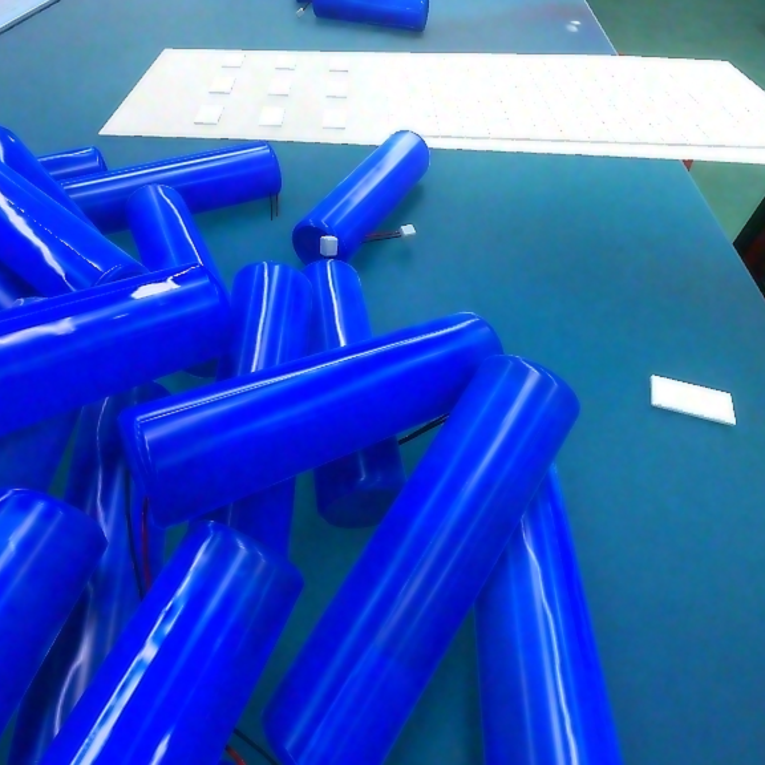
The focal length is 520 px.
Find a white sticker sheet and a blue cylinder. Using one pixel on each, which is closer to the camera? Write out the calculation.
White sticker sheet: pixel (654, 86), depth ~ 25.9 cm
Blue cylinder: pixel (373, 675), depth ~ 6.9 cm
Comparison: 6.9 < 25.9
Answer: blue cylinder
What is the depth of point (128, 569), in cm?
8.3
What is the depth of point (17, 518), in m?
0.067
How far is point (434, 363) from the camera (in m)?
0.090
